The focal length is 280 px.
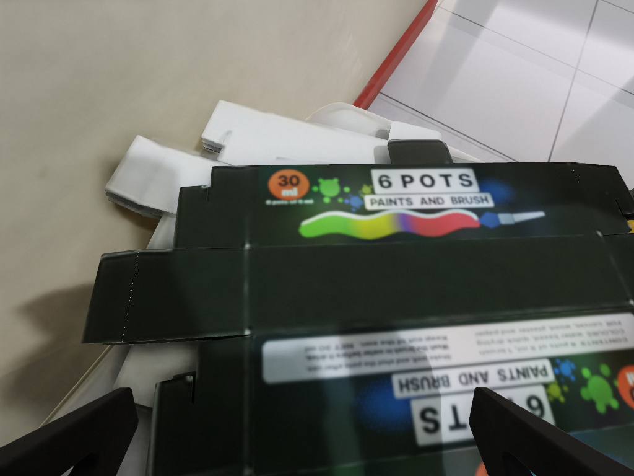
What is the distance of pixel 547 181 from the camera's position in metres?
0.140

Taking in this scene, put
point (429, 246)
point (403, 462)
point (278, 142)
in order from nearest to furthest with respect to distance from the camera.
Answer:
1. point (403, 462)
2. point (429, 246)
3. point (278, 142)

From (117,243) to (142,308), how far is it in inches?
4.20

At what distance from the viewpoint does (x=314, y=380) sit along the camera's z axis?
9.7cm

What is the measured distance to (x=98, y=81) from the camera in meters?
0.120

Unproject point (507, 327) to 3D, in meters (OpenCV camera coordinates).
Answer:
(0.074, 0.035, 0.111)

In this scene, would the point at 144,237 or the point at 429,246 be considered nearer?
the point at 429,246

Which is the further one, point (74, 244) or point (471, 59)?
point (471, 59)

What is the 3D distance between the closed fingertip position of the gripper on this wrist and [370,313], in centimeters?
3.9

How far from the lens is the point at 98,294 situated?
97mm

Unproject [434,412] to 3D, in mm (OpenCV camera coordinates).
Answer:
(40, 60, 97)

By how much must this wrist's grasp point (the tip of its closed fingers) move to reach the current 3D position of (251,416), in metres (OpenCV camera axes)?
(-0.017, 0.008, 0.007)

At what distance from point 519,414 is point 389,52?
69.6 centimetres

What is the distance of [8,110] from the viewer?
0.099 metres

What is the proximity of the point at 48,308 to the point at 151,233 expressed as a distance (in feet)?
0.227

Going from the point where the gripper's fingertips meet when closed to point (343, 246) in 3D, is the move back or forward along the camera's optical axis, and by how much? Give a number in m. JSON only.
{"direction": "forward", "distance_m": 0.033}

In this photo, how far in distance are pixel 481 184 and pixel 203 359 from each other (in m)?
0.140

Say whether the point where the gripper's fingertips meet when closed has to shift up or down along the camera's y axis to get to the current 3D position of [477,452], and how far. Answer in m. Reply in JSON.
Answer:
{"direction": "down", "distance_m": 0.022}

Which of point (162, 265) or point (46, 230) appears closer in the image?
point (162, 265)

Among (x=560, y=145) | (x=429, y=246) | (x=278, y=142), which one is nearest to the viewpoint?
(x=429, y=246)

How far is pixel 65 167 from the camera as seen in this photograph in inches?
4.96

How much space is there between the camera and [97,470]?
0.069 metres

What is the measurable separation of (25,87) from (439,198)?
0.165 m

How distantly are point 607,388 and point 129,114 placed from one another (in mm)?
236

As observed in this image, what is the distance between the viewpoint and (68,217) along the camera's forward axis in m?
0.139

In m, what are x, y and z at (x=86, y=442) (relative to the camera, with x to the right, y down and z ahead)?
(-0.054, 0.048, 0.066)

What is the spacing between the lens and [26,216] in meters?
0.122
